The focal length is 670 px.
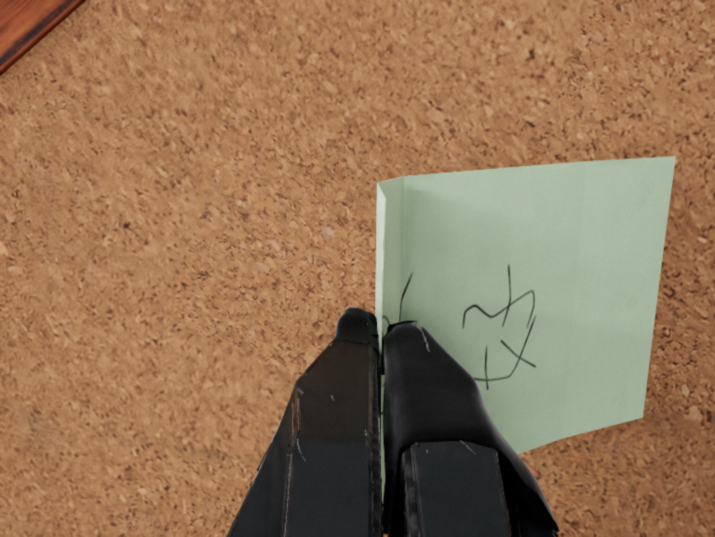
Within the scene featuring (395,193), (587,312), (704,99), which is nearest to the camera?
(395,193)

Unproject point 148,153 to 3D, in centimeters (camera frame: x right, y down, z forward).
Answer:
(-5.9, -3.3, 19.0)

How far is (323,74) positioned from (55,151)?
0.079 metres

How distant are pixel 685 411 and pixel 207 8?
0.577 ft

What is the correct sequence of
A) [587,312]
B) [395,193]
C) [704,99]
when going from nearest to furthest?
[395,193] < [587,312] < [704,99]

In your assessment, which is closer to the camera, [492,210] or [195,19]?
[492,210]

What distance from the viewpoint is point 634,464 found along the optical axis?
0.623 feet

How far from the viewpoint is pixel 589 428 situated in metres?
0.127

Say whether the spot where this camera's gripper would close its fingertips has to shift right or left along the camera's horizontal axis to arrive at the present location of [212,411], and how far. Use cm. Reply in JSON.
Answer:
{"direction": "left", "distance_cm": 4.4}

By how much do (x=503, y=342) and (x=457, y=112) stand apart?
9.6cm

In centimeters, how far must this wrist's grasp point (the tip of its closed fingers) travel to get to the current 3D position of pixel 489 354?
2.7

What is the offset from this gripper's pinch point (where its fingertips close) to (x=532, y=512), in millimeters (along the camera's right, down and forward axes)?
(13, 14, -30)

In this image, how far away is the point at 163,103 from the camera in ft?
0.621

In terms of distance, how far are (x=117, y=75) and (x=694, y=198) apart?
16.6 cm

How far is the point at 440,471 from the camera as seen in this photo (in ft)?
0.189

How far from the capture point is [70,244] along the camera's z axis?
191 millimetres

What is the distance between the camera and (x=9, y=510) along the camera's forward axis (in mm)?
193

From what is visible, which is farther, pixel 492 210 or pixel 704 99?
pixel 704 99

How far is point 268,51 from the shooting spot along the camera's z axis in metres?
0.188

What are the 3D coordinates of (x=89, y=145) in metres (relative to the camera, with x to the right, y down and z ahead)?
(-0.076, -0.035, 0.190)

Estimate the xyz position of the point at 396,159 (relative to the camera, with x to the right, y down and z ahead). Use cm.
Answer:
(1.1, -3.1, 18.9)

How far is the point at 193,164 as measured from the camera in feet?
0.622

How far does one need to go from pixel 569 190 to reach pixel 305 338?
3.92 inches

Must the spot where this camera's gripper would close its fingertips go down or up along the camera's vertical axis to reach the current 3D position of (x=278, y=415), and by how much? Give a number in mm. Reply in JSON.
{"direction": "down", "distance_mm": 33}

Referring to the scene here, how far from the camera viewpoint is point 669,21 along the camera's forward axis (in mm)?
186

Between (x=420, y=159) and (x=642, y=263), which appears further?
(x=420, y=159)

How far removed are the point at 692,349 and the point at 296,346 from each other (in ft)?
0.366
